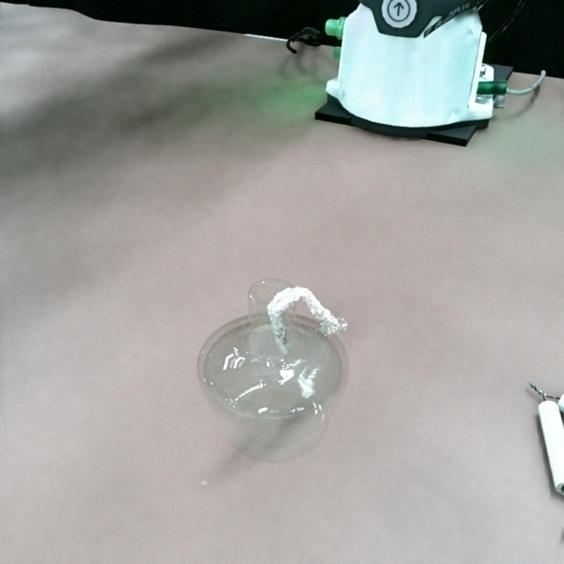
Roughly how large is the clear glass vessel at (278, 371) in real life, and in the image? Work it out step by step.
Real size ≈ 8.7 cm
Endpoints: (224, 438), (329, 311)
Size in pixels = √((329 - 224)² + (438 - 311)²) = 165 px
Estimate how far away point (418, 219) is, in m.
0.541
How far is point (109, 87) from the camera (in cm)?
80.4
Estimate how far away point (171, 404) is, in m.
0.372
